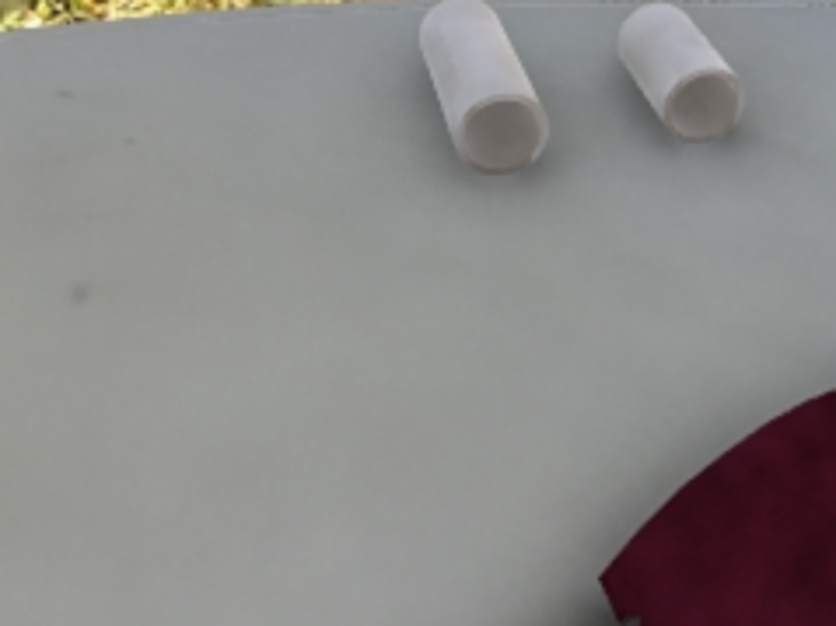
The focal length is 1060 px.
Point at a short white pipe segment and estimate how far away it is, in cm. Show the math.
Position in the image: (484, 131)
Opposite edges: (440, 105), (520, 65)
Apparent size = √((520 − 440)² + (105 − 65)²) = 89 px
Actual size ≈ 1.8 cm
Distance = focal length × actual size ÷ apparent size = 1060 × 1.8 ÷ 89 = 21.4 cm
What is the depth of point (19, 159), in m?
0.211
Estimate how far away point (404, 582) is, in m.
0.138
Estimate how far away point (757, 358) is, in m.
0.176
